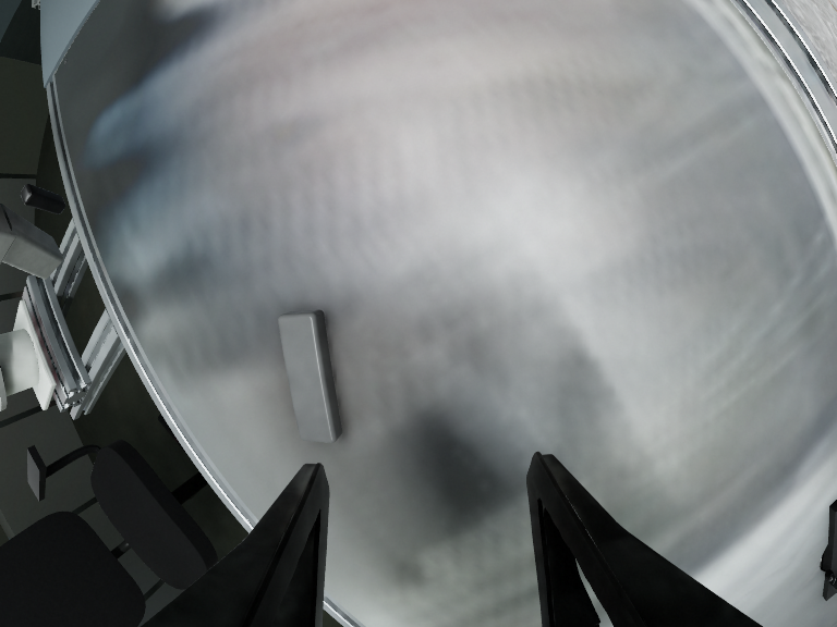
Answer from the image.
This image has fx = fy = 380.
fingertip-to-point 388,58 displacement - left: 17 millimeters; up: 121 millimeters; forward: 154 millimeters
the grey block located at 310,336 side relative to gripper (left/right) - left
axial distance tip to the grey block - 99 millimeters
lateral correction for point 195,426 - left
